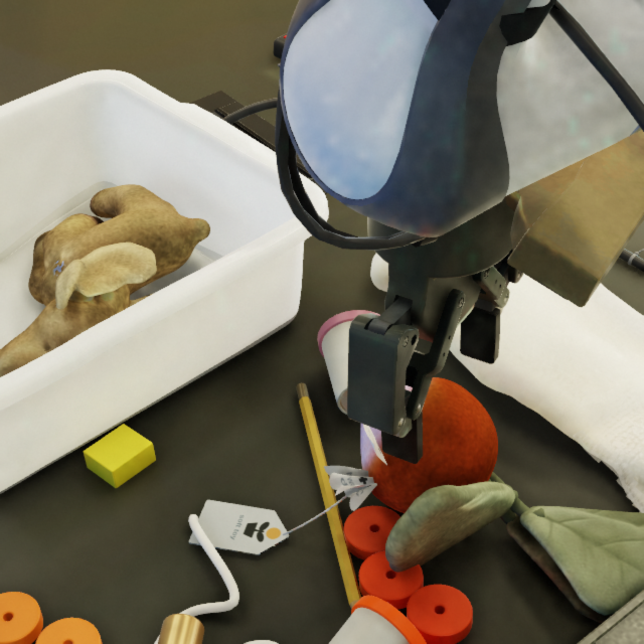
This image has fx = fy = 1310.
Question: Give me the direct distance from the pencil at (x=324, y=484) to the surface at (x=601, y=12).
A) 21.1 cm
B) 40.5 cm
Answer: B) 40.5 cm

Question: Given the pencil at (x=324, y=484) and the surface at (x=181, y=211), return the one closer to the camera.
A) the pencil at (x=324, y=484)
B) the surface at (x=181, y=211)
Answer: A) the pencil at (x=324, y=484)

Question: Under 53 cm from the camera, the white cord at (x=231, y=587)?
A) Yes
B) No
Answer: B) No

Question: For the surface at (x=601, y=12) and the surface at (x=445, y=448), which is farther from the camera?
A) the surface at (x=445, y=448)
B) the surface at (x=601, y=12)
Answer: A) the surface at (x=445, y=448)

Question: What's the depth to the surface at (x=243, y=465)?
A) 80.5 cm
B) 171.7 cm
C) 366.3 cm
Answer: A) 80.5 cm

